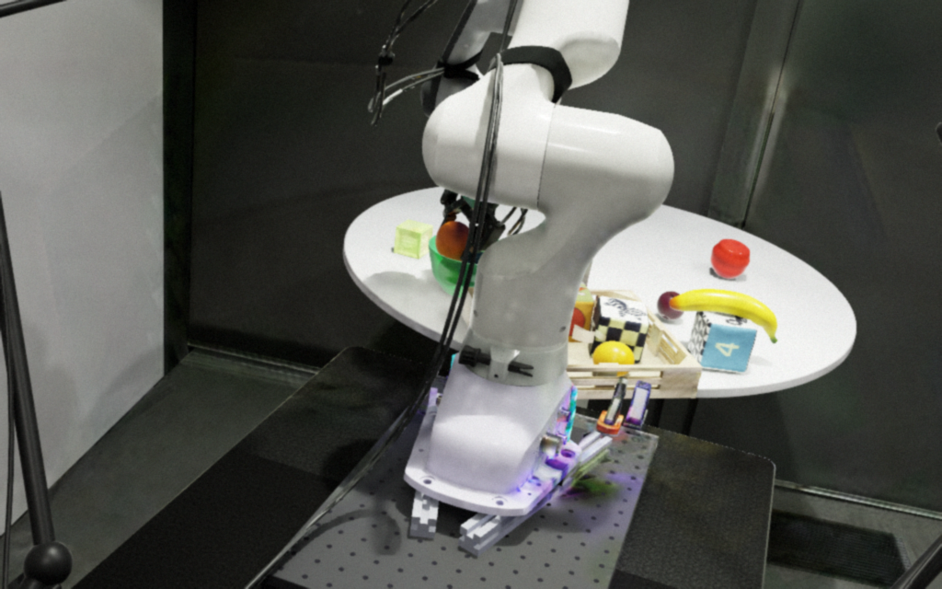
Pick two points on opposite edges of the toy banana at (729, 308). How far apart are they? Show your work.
Actual span ~ 15.7 cm
Edges: (683, 293), (777, 324)
Apparent span = sqrt((777 - 683)**2 + (324 - 293)**2) = 99 px
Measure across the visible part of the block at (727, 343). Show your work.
Actual span ~ 10.4 cm
Edges: (691, 335), (752, 349)
Apparent span = sqrt((752 - 691)**2 + (349 - 335)**2) = 63 px
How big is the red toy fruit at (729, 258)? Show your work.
Actual span ~ 7.9 cm
Edges: (729, 239), (729, 278)
Apparent span = 278 - 239 = 39 px
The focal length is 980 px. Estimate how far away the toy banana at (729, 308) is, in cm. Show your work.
Depth = focal length * actual span / apparent span = 980 * 15.7 / 99 = 155.4 cm
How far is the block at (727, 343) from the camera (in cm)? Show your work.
Depth = focal length * actual span / apparent span = 980 * 10.4 / 63 = 161.8 cm
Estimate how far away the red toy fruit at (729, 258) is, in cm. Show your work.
Depth = focal length * actual span / apparent span = 980 * 7.9 / 39 = 198.5 cm
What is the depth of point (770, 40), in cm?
224.7
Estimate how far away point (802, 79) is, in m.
2.244
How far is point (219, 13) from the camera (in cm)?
250.6
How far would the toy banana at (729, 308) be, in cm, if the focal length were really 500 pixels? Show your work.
Depth = focal length * actual span / apparent span = 500 * 15.7 / 99 = 79.3 cm
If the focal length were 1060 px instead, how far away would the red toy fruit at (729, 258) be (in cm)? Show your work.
Depth = focal length * actual span / apparent span = 1060 * 7.9 / 39 = 214.7 cm
